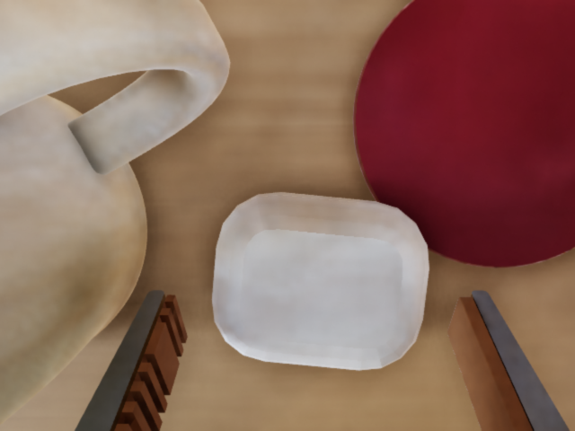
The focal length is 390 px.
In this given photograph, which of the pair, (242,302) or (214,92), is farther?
(242,302)

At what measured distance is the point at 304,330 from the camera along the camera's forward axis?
97 mm

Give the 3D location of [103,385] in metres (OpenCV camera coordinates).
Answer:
(-0.035, 0.033, 0.076)

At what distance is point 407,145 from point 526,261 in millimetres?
48

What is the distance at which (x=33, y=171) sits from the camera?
64mm

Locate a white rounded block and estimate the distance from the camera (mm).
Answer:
(359,297), 95 mm

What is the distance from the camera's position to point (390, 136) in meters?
0.108

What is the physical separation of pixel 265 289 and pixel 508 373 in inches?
2.18

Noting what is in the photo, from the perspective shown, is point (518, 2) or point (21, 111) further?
point (518, 2)

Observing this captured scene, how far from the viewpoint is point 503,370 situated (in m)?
0.075

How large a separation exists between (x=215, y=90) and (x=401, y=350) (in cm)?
7.6

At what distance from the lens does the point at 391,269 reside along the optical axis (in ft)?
0.310

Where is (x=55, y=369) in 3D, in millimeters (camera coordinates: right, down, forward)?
(-45, 30, 78)

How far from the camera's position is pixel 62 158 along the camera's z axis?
0.240 feet

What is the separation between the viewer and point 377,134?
0.108 m

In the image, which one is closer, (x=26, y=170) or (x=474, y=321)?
(x=26, y=170)

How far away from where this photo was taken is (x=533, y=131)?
4.15 inches

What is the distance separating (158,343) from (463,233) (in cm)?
8.5
